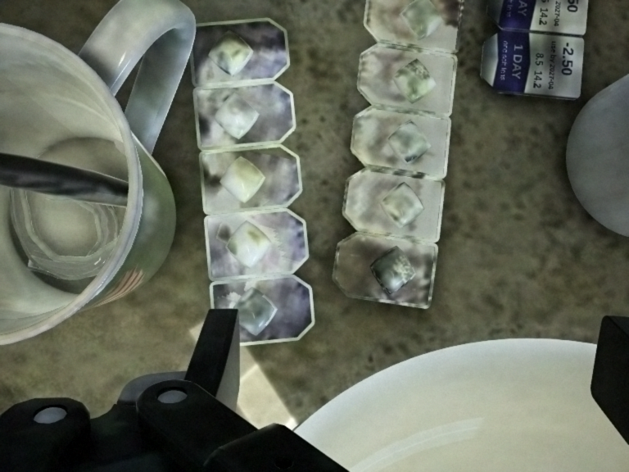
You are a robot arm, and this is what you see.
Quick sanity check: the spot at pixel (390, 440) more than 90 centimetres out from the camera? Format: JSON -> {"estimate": false}
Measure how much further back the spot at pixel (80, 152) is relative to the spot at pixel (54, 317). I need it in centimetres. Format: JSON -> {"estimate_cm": 10.4}
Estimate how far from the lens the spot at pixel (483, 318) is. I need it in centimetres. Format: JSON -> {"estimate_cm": 29.5}
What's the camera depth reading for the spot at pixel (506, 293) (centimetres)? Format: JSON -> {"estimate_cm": 29.6}
